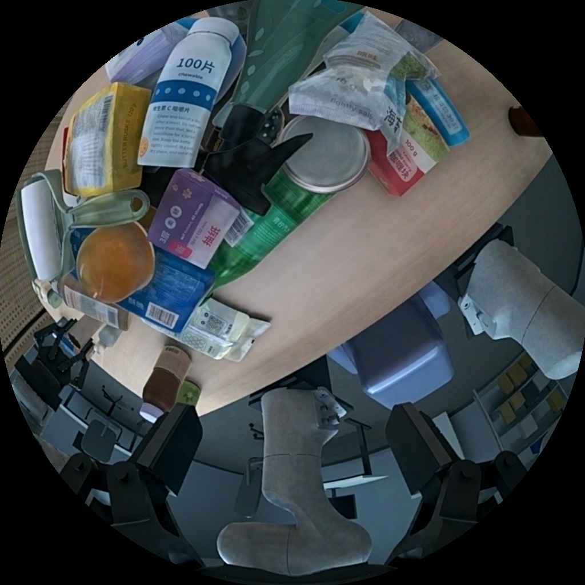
Prompt: Who's closer to the camera, the lint roller seen at (119, 205) or the white pill bottle seen at (188, 88)? Answer in JSON.
Response: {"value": "white pill bottle"}

Prompt: Who's closer to the camera, the round orange container seen at (110, 276) or the spot at pixel (297, 459)? Answer in JSON.
Response: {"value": "round orange container seen at (110, 276)"}

Prompt: Who's closer to the camera, the spot at pixel (145, 243) or the dark green translucent bottle seen at (263, 64)? Answer in JSON.
Response: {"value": "dark green translucent bottle seen at (263, 64)"}

Prompt: Who's closer to the camera, the spot at pixel (309, 437) or the spot at pixel (220, 164)? Answer in JSON.
Response: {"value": "spot at pixel (220, 164)"}

Prompt: Who's closer to the camera, the spot at pixel (380, 109) or the spot at pixel (210, 380)? Answer in JSON.
Response: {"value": "spot at pixel (380, 109)"}

